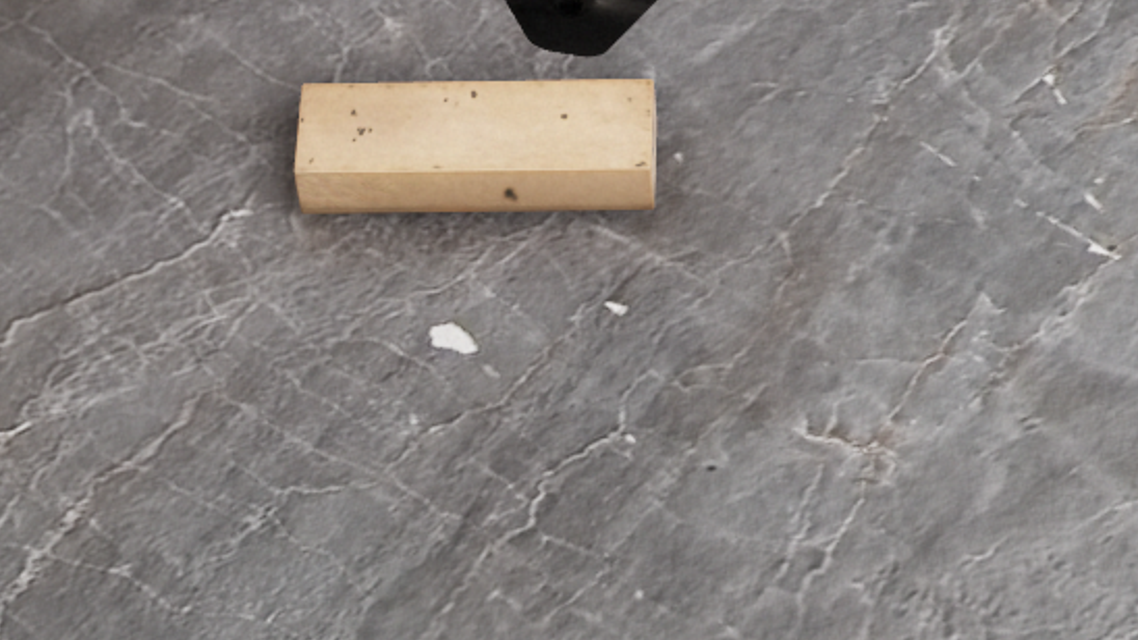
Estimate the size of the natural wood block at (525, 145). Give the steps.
True size ~ 7.5 cm
Endpoints: (297, 148), (655, 144)
Size in the image = sqrt((655 - 297)**2 + (148 - 144)**2) = 358 px
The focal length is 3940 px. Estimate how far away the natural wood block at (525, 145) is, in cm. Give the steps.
Distance = focal length * true size / size in the image = 3940 * 7.5 / 358 = 82.5 cm
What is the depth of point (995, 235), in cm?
82.1
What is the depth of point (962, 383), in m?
0.798
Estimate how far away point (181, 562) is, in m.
0.784
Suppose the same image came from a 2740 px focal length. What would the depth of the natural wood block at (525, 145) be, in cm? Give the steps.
Distance = focal length * true size / size in the image = 2740 * 7.5 / 358 = 57.4 cm
